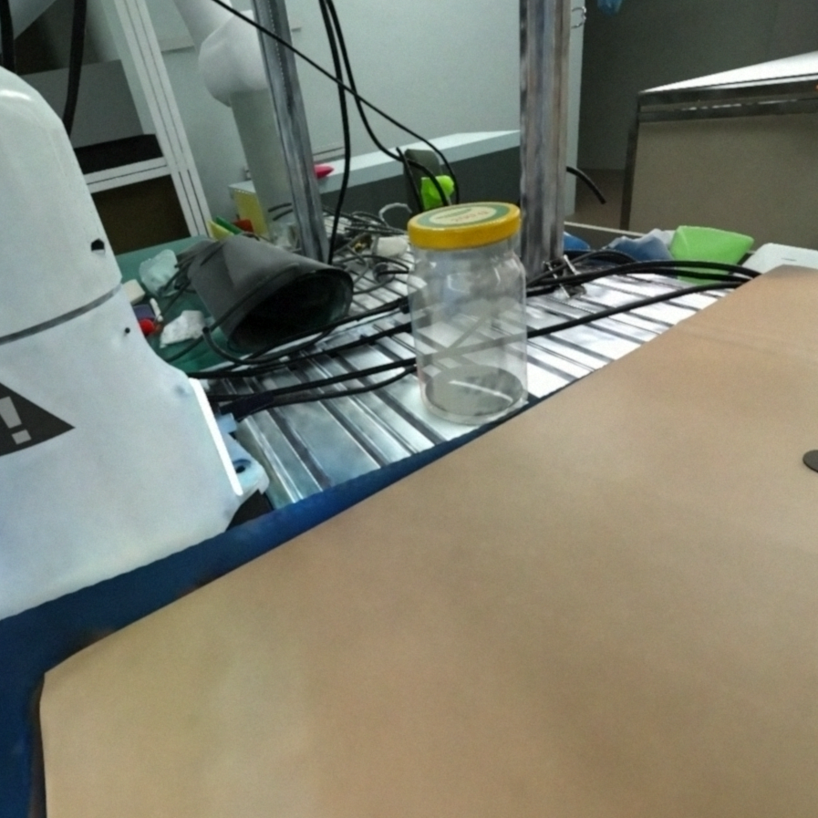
(1) Test: the clear container at 468,334 width greater than 10 centimeters? (yes/no)
Solution: no
